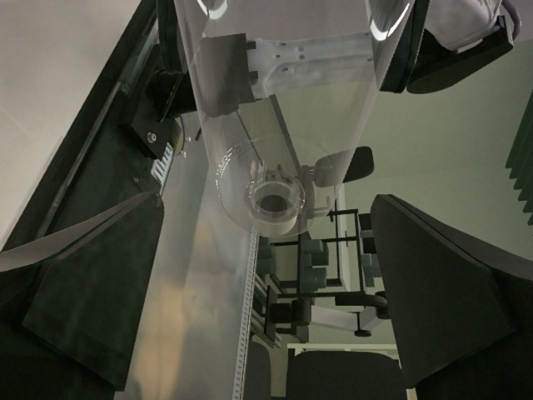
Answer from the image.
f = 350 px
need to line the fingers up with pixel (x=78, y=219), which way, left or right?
left
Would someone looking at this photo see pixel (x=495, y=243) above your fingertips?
no
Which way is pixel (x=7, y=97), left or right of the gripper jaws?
left
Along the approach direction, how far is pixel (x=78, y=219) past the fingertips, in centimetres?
9.0 centimetres
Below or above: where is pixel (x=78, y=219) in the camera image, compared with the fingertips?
below
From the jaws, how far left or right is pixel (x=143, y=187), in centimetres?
left by 17.3 centimetres
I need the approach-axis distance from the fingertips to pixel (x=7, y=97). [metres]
0.155 metres
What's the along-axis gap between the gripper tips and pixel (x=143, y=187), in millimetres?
180 millimetres
